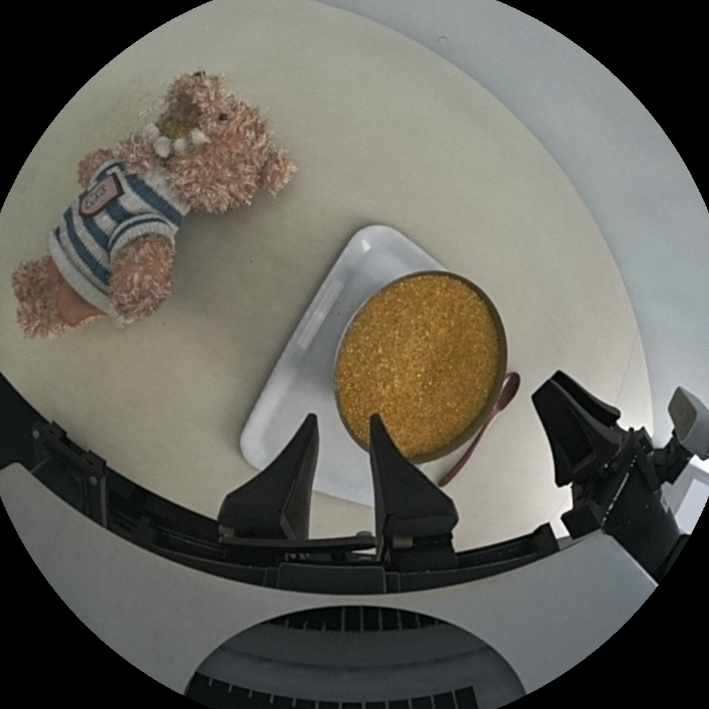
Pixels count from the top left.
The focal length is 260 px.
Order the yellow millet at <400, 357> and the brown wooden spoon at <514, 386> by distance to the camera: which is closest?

the yellow millet

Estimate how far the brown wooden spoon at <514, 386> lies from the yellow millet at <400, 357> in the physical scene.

approximately 8.6 inches

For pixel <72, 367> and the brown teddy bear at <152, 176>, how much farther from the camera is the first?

approximately 2.4 inches

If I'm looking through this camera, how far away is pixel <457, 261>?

approximately 10.1 inches

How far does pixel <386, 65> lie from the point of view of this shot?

approximately 7.3 inches

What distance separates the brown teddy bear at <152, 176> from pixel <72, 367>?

approximately 9.1 inches

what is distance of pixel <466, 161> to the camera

approximately 9.3 inches

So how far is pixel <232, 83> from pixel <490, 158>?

approximately 12.8 inches

